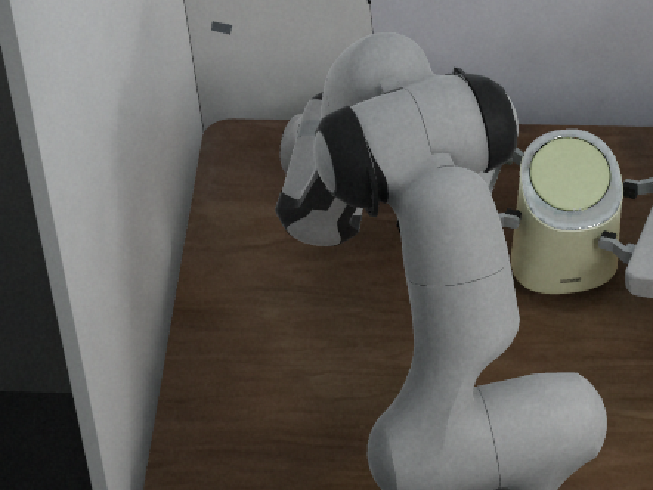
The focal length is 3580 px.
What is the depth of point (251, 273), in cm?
432.4
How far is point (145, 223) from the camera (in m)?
4.194
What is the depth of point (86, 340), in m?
3.838
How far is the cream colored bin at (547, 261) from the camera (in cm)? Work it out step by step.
True size ≈ 20.1 cm
Edges: (561, 293), (575, 129)
Apparent size = √((575 - 561)² + (293 - 129)²) = 165 px
Distance from the camera = focal length × true size / apparent size = 3580 × 20.1 / 165 = 436.1 cm
